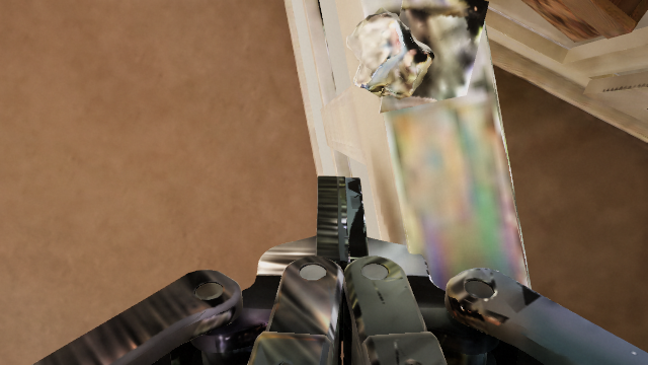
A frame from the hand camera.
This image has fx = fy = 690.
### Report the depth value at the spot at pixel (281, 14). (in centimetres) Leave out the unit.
109.6

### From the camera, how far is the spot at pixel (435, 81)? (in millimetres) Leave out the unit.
142

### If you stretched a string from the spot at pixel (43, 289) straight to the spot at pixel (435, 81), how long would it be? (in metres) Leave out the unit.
1.108

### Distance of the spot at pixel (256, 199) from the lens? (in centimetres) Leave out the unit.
112.1

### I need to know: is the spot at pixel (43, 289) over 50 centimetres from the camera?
Yes

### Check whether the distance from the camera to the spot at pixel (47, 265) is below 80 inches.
Yes

